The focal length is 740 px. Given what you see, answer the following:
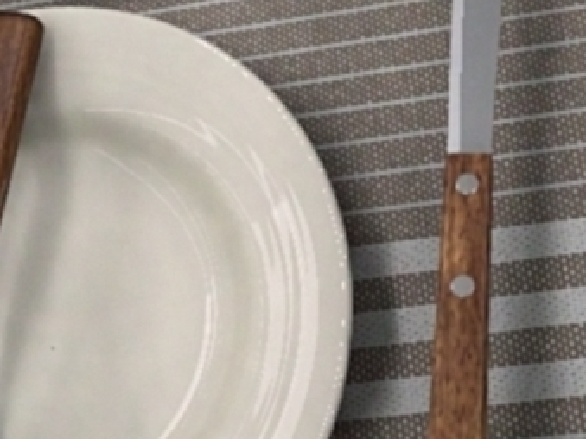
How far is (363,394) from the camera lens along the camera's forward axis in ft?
0.775

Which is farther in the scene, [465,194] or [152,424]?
[152,424]

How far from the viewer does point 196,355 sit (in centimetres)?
25.1

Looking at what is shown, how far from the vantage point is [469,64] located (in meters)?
0.204

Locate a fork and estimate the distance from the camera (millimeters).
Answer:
(11, 30), 265 millimeters

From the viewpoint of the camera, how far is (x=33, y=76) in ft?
0.882

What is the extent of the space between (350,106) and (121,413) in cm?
13.1

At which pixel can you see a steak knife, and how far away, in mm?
(467,230), 186 mm

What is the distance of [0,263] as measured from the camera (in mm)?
281

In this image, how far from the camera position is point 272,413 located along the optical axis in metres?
0.217

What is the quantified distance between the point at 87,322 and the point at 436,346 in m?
0.135

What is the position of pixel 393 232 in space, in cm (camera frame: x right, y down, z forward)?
(3.4, 0.4, 24.9)

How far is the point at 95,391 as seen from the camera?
25.8 centimetres

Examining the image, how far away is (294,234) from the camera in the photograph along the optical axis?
0.754ft

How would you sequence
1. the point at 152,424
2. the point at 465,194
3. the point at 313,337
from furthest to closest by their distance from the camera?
1. the point at 152,424
2. the point at 313,337
3. the point at 465,194

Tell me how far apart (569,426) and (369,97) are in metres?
0.131

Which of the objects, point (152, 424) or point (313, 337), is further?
point (152, 424)

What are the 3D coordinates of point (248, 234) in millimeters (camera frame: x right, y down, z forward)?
(-13, 5, 241)
